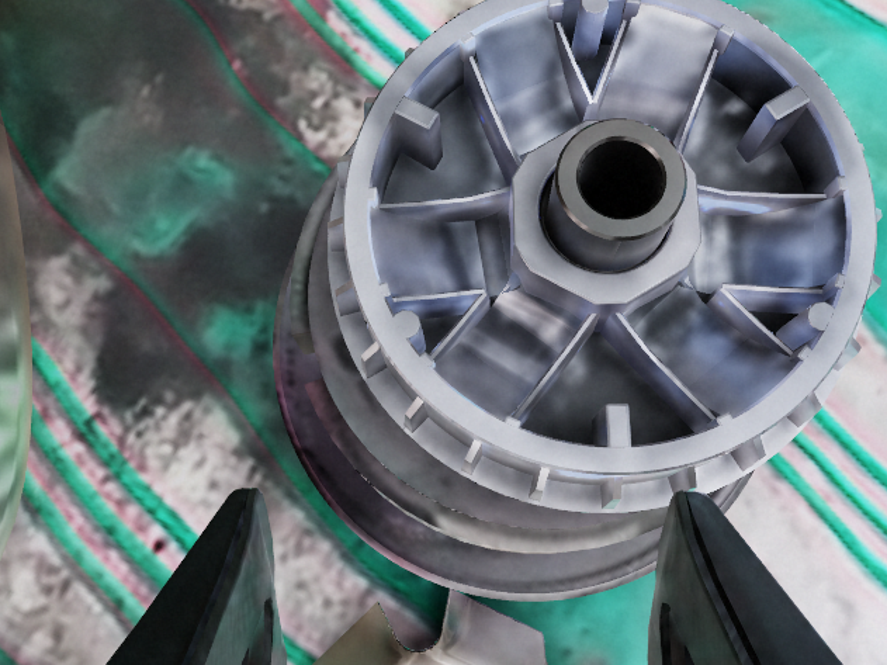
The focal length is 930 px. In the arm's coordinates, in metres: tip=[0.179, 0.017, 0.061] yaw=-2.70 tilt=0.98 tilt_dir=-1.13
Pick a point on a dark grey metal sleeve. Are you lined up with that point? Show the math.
Dark grey metal sleeve: pixel (623, 200)
Spot straight below the gripper: (451, 554)
Gap right in the picture ≈ 0.036 m
Gap up in the picture ≈ 0.071 m
Picture right, in the arm's axes = (cos(yaw), sin(yaw)) = (cos(-2.70), sin(-2.70)) = (-0.904, -0.427)
Picture up, in the arm's axes = (-sin(yaw), cos(yaw)) = (0.427, -0.904)
Move = gap right × picture right + gap up × picture up = 0.036 × (-0.904, -0.427) + 0.071 × (0.427, -0.904) = (-0.002, -0.080) m
New position = tip + move = (0.179, 0.017) + (-0.002, -0.080) = (0.177, -0.063) m
Length of the move = √((-0.002)² + (-0.080)²) = 0.080 m
Lined up (within 0.02 m)? 0.080 ≥ 0.02, so no
